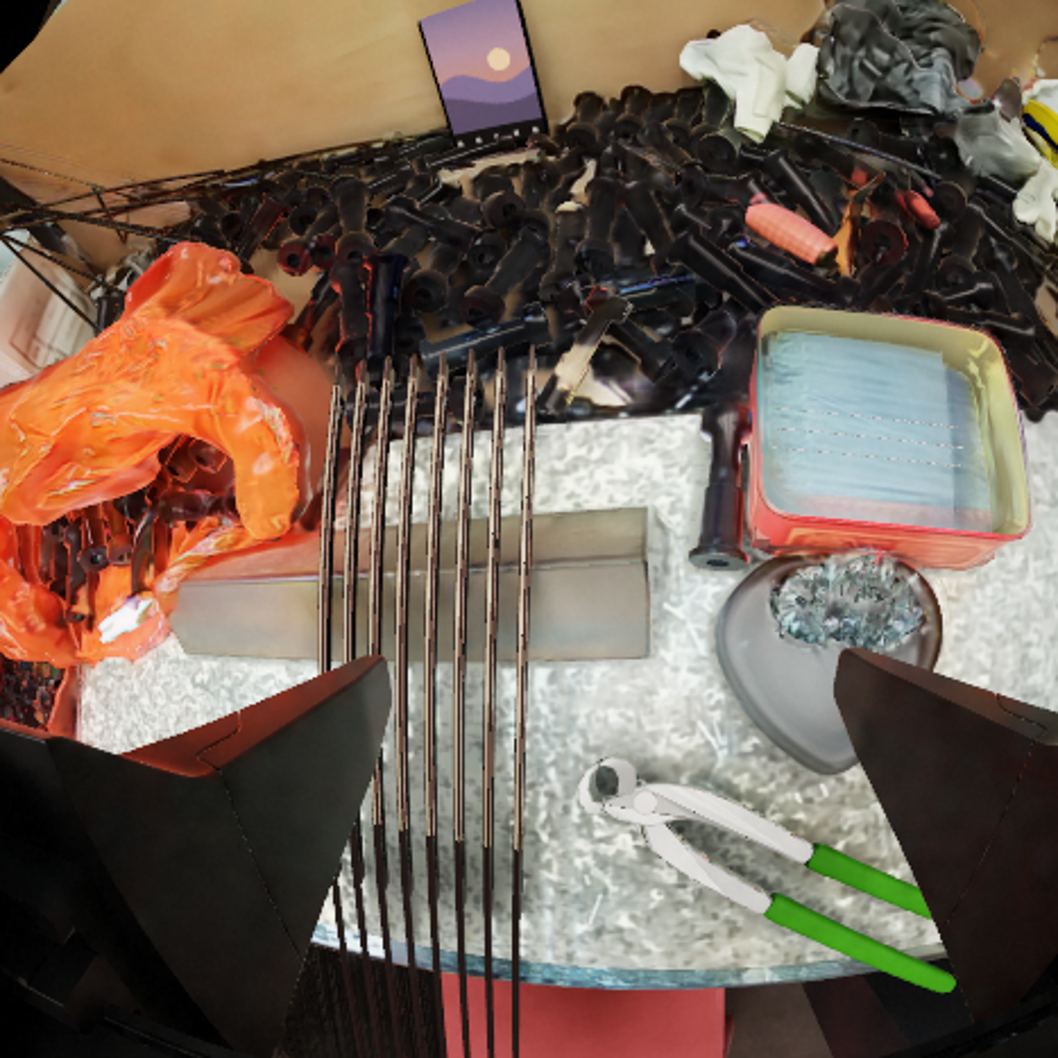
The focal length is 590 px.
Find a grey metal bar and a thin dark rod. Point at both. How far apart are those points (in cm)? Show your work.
Grey metal bar: pixel (587, 603), depth ≈ 23.6 cm
Thin dark rod: pixel (431, 696), depth ≈ 23.0 cm
Gap in the image plane ≈ 7.4 cm
Depth gap = 23.6 - 23.0 = 0.6 cm
Straight-line distance = √(gap in the image plane² + depth gap²) = √(7.4² + 0.6²) = 7.4 cm
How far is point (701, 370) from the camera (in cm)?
27.7
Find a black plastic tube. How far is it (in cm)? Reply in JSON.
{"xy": [356, 205], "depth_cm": 32.5}
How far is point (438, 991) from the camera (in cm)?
22.2
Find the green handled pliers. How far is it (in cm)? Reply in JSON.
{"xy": [714, 875], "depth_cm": 20.5}
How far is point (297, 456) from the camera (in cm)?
25.4
